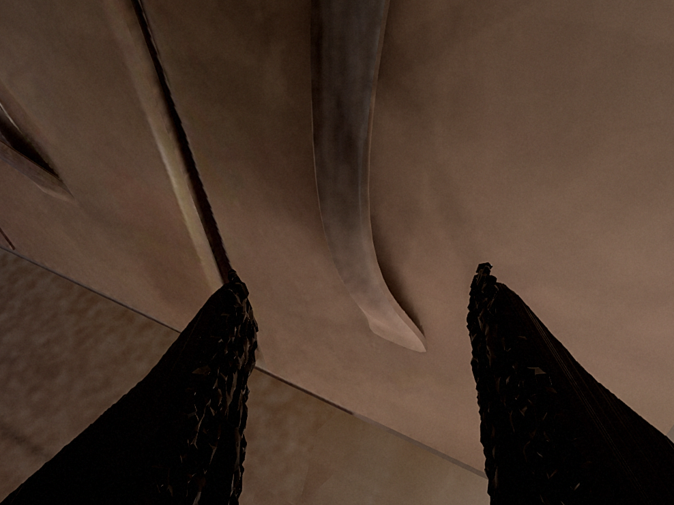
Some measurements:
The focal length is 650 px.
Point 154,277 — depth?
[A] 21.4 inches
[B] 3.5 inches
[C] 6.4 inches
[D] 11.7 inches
D
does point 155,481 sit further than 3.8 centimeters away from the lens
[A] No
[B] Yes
B
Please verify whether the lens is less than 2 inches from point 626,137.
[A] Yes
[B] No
B
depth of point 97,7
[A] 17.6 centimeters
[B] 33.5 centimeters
A
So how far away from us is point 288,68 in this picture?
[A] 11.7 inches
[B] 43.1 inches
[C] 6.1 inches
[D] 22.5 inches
C
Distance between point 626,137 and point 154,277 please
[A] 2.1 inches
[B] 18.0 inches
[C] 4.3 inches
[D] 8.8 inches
D
